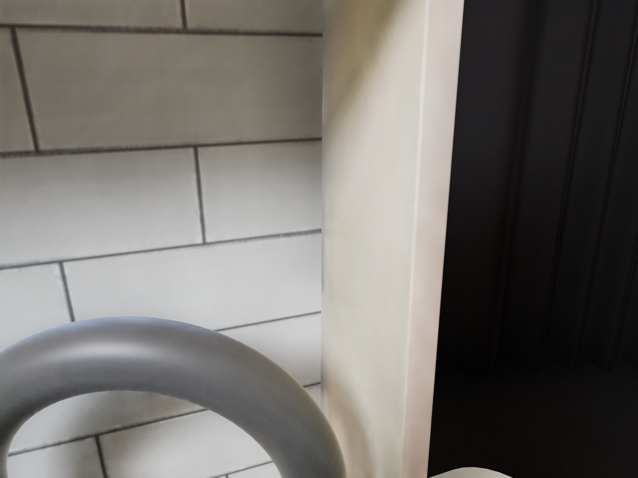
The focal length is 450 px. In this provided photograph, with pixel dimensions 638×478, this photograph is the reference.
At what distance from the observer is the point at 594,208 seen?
1.12m

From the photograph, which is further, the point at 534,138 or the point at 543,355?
the point at 543,355

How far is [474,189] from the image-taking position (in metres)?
1.09

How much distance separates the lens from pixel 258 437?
12.5cm

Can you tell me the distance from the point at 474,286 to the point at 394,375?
1094 millimetres

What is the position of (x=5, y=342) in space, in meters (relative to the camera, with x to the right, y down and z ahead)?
(-0.110, 0.036, 0.159)

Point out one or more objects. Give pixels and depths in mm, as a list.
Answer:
- tap spout (301,437): 126 mm

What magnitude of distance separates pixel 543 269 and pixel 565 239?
4.41 inches

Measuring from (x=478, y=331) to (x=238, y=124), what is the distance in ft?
3.80

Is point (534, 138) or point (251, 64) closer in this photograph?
point (251, 64)

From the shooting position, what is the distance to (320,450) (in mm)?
129

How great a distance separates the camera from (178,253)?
170mm

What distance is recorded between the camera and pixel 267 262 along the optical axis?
183 mm

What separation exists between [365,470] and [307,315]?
6.4 cm

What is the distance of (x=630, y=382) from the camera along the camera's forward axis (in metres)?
1.20

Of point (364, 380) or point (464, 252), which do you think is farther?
point (464, 252)

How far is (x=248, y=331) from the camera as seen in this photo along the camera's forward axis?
190mm

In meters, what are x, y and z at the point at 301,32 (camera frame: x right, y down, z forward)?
(-0.006, -0.073, 0.161)
